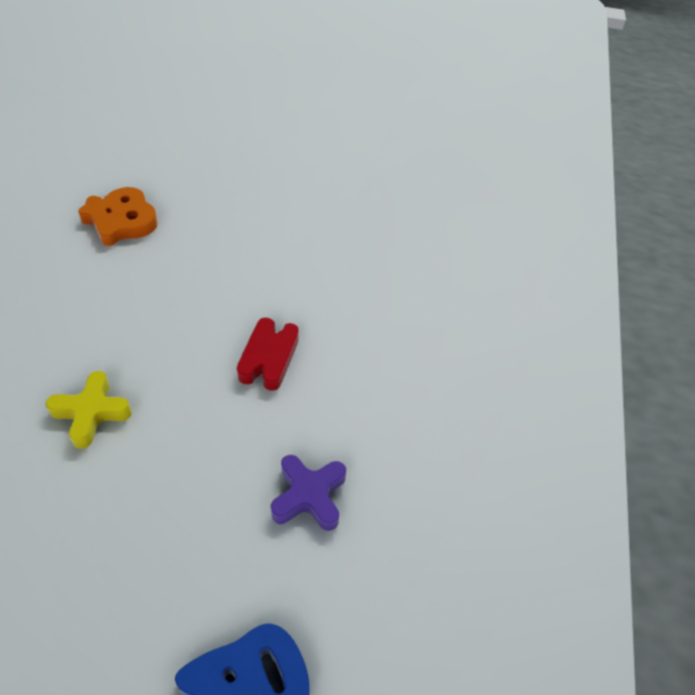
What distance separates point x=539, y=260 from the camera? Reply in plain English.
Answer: Roughly 37.6 centimetres.
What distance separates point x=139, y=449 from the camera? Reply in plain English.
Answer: Roughly 30.0 centimetres.
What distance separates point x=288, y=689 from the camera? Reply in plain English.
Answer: Roughly 24.1 centimetres.
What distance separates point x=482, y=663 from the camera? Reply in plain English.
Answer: Roughly 25.5 centimetres.
